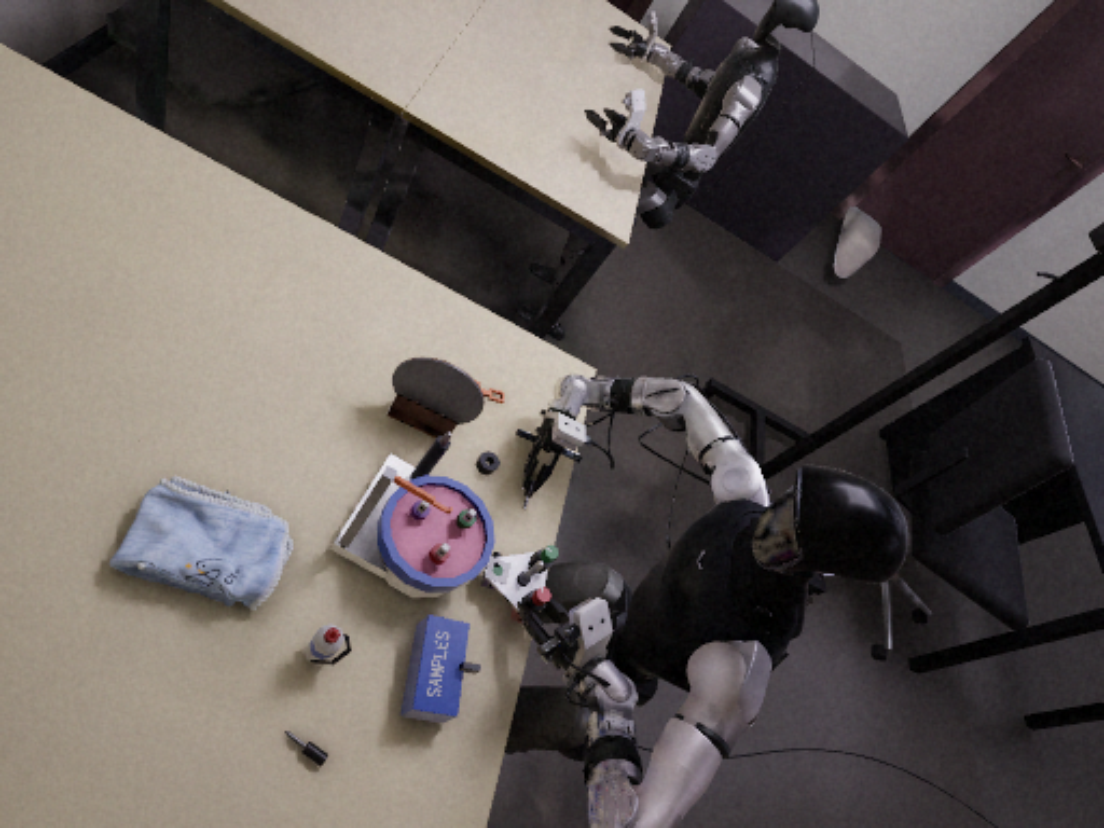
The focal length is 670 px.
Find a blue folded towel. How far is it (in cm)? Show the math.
Location: (225, 555)
Edge pixels: (189, 592), (221, 491)
Size in pixels = √((221 − 189)² + (592 − 491)²) = 106 px
Actual size ≈ 12.4 cm
Depth = focal length × actual size ÷ size in pixels = 670 × 12.4 ÷ 106 = 78.4 cm
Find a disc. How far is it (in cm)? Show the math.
Location: (462, 399)
Edge pixels: (399, 366), (482, 407)
Size in pixels = √((482 − 399)² + (407 − 366)²) = 93 px
Actual size ≈ 14.0 cm
Depth = focal length × actual size ÷ size in pixels = 670 × 14.0 ÷ 93 = 100.9 cm
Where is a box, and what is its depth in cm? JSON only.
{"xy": [436, 652], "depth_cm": 85.0}
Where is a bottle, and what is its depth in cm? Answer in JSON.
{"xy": [335, 635], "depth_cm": 76.7}
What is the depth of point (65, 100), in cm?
107.1
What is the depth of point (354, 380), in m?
1.060
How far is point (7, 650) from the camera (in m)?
0.697
